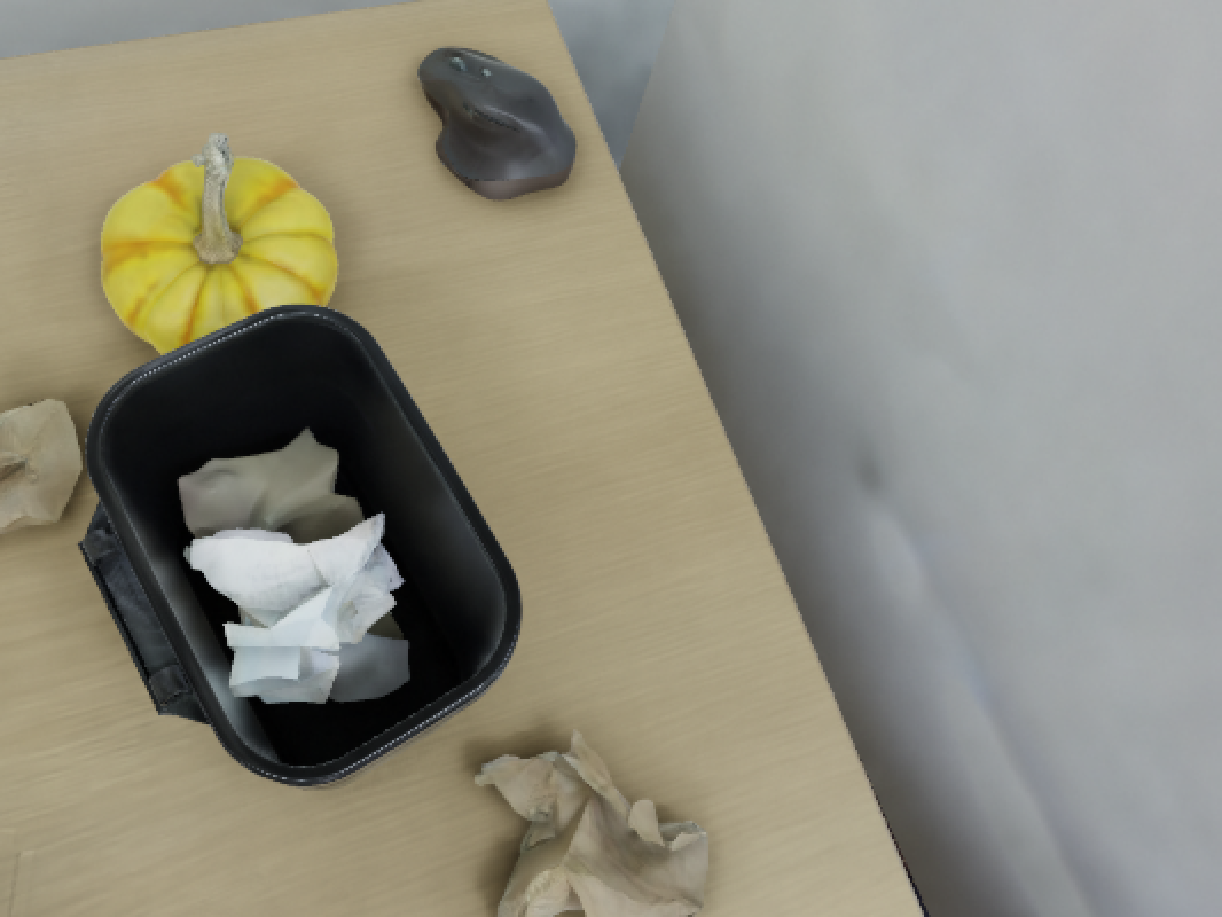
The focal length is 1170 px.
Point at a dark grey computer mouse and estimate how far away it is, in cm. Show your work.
Position in the image: (494, 97)
Opposite edges: (482, 53), (518, 197)
Apparent size = √((518 − 482)² + (197 − 53)²) = 148 px
Physical size ≈ 10.2 cm
Distance = focal length × physical size / apparent size = 1170 × 10.2 / 148 = 80.6 cm
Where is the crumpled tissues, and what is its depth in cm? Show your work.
Position in the image: (269, 645)
Opposite edges: (290, 536), (307, 701)
Apparent size = √((307 − 290)² + (701 − 536)²) = 166 px
Physical size ≈ 7.6 cm
Distance = focal length × physical size / apparent size = 1170 × 7.6 / 166 = 53.6 cm
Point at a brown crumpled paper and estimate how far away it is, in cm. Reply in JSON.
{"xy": [604, 860], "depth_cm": 56.5}
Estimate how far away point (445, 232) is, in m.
0.74
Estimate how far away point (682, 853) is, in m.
0.58
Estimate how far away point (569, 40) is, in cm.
108.9
